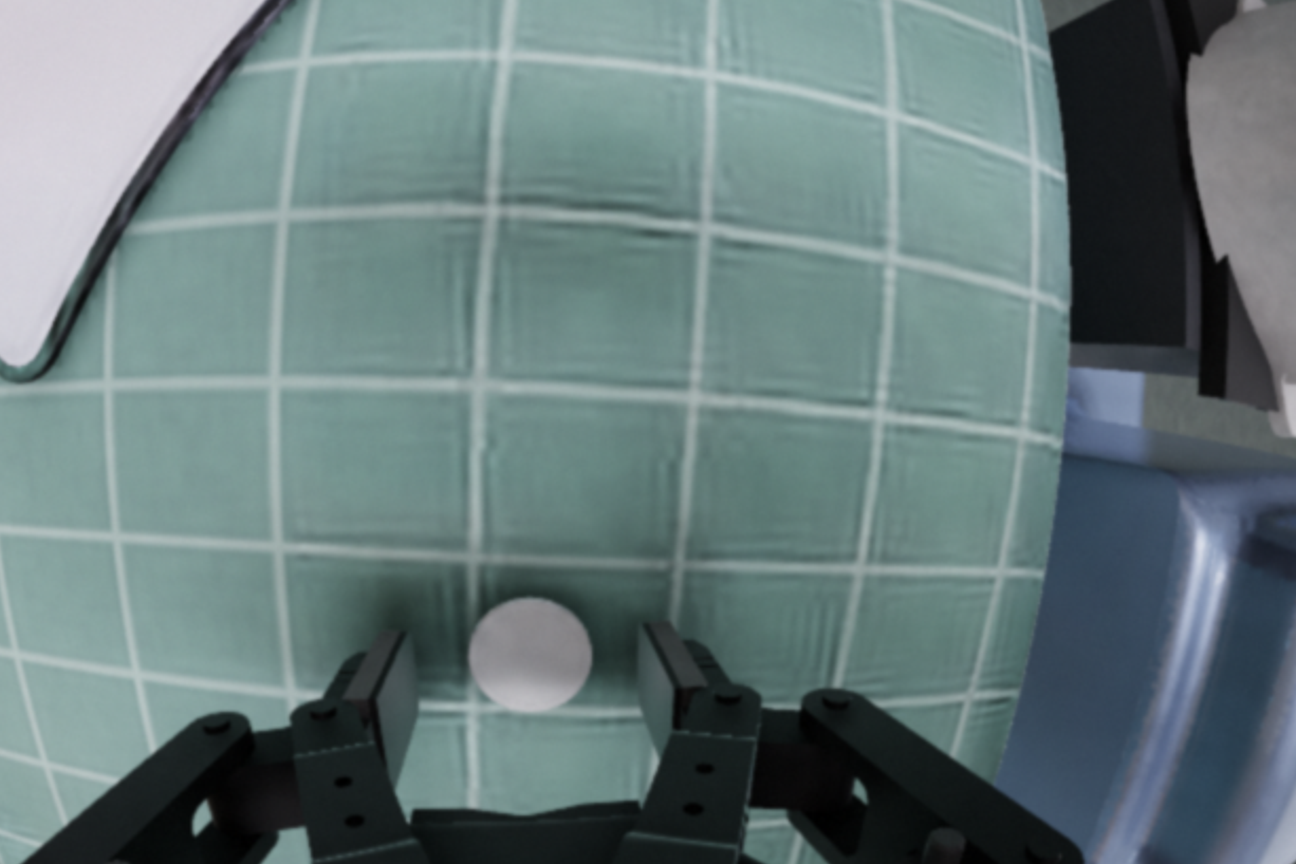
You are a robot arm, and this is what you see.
Q: Is the breadth of the white disc smaller than 5 cm? True or false?
A: true
Q: From where this photo was taken, how far away is the silver-grey rounded rectangle? Use cm. Round it.
A: It's roughly 12 cm from the lens.
Q: In this picture, how far from the camera is the white disc? Use cm. Round it.
A: Estimated at 15 cm.
